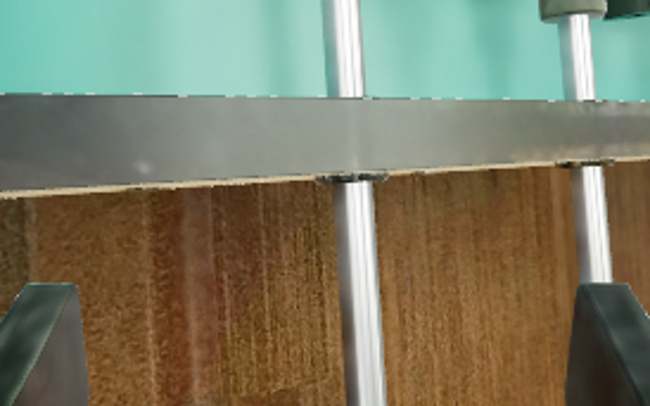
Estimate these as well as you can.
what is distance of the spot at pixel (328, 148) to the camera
Around 28.5 centimeters.
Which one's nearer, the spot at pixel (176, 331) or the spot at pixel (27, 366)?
The spot at pixel (27, 366).
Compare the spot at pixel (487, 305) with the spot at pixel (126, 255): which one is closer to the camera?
The spot at pixel (126, 255).
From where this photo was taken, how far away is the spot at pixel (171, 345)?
Around 117.7 centimeters.
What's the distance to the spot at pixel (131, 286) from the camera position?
Around 114.3 centimeters.
